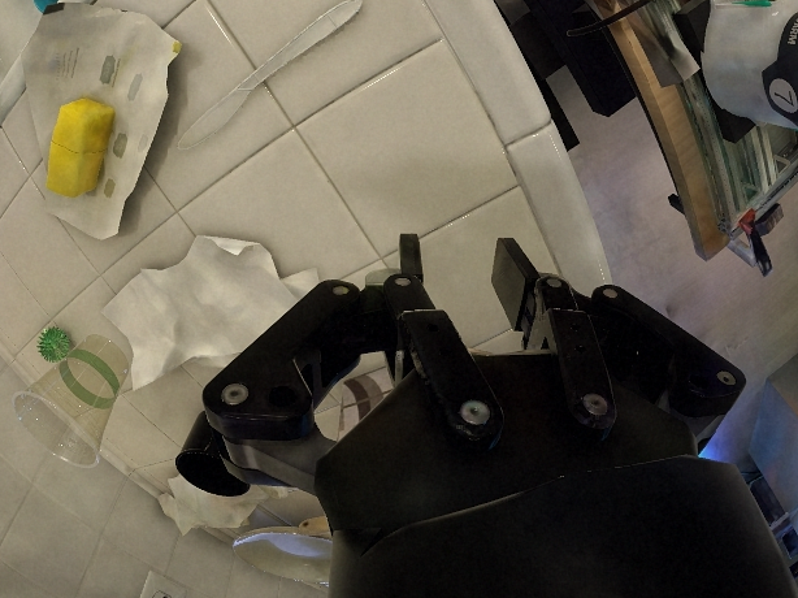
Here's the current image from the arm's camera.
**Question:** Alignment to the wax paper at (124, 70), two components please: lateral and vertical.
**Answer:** Left: 210 mm, up: 88 mm

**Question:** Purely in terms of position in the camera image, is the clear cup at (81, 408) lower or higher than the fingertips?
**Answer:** Lower

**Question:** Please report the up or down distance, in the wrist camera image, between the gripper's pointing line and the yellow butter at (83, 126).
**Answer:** Up: 55 mm

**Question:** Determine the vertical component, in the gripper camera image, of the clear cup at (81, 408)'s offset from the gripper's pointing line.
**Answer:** Down: 153 mm

